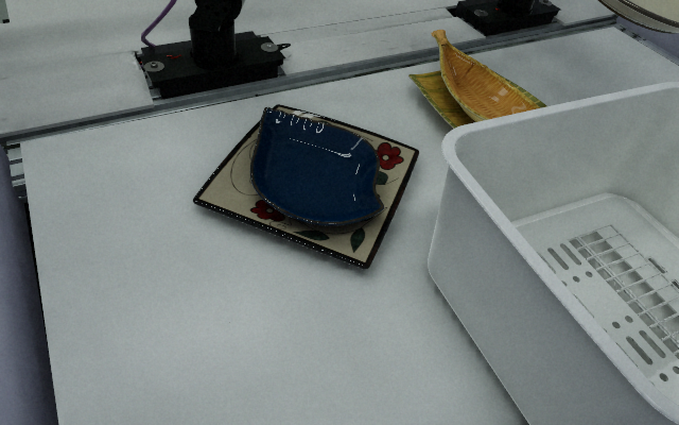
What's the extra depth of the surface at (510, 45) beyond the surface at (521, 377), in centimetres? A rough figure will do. I'd say 54 cm.
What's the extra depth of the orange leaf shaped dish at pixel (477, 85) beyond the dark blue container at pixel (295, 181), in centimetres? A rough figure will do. I'd say 16 cm.
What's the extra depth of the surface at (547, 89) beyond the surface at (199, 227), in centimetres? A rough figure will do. I'd say 28 cm.
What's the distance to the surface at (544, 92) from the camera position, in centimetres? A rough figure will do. Close to 80 cm.
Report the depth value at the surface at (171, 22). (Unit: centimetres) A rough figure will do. Close to 81 cm.
